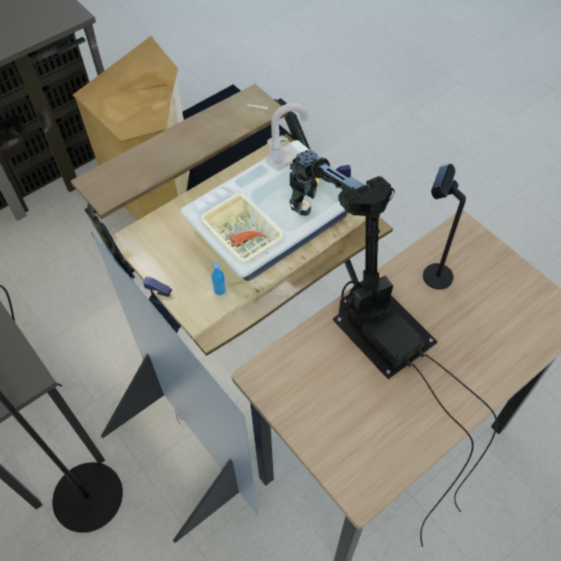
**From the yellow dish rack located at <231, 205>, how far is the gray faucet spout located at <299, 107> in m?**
Best guess: 0.30 m.

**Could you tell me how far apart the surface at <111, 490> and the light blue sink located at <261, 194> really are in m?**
About 1.07 m, straight-line.

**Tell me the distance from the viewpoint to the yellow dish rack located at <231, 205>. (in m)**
1.73 m, roughly.

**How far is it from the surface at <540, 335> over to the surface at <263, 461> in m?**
Roughly 0.84 m.

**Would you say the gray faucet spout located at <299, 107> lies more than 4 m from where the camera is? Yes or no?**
no

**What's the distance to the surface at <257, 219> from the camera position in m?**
Maybe 1.72 m.

